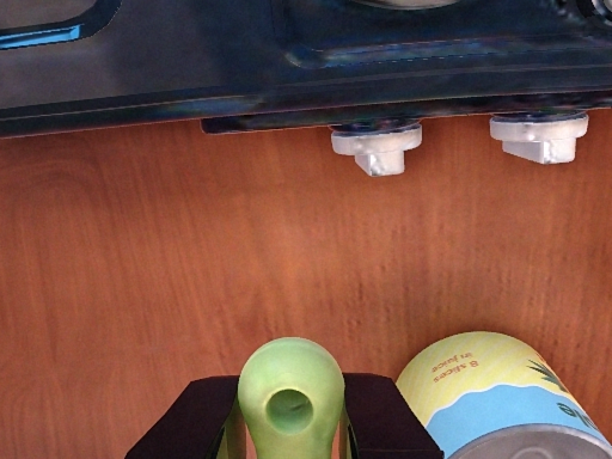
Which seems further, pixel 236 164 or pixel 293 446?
pixel 236 164

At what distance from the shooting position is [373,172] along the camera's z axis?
150 millimetres

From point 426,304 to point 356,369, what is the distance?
0.123ft

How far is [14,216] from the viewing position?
19.0cm

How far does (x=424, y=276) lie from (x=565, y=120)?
0.07m

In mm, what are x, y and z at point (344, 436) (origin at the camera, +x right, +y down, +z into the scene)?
(8, 42, 110)

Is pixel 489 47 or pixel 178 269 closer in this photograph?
pixel 489 47

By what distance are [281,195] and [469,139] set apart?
67 mm

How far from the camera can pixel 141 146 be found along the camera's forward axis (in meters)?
0.18

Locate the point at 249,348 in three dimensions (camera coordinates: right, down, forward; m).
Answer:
(-0.022, 0.045, 0.206)

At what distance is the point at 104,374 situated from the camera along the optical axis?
209mm

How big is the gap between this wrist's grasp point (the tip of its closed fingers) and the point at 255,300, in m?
0.08

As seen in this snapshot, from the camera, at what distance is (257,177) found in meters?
0.19

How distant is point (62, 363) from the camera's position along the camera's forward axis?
20.8 centimetres

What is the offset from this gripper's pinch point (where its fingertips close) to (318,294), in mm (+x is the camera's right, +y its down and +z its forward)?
(8, -18, 73)

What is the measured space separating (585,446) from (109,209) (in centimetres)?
17.1

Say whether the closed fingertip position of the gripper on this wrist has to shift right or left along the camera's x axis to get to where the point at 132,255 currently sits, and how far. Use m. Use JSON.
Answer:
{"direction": "left", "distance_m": 0.060}

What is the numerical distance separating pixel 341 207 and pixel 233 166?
40 mm

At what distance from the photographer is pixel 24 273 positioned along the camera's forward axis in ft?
0.65

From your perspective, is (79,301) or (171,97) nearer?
(171,97)

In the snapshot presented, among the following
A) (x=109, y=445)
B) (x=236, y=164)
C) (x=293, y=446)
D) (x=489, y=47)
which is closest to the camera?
(x=293, y=446)

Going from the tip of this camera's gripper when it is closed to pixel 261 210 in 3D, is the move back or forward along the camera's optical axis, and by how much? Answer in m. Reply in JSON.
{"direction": "forward", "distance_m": 0.063}

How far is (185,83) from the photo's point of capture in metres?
0.13

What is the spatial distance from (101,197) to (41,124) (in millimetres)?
52

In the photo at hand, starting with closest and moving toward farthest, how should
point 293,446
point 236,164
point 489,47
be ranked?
point 293,446
point 489,47
point 236,164

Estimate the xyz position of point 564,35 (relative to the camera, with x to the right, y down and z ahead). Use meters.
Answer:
(0.064, -0.048, 0.134)

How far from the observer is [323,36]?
0.13m
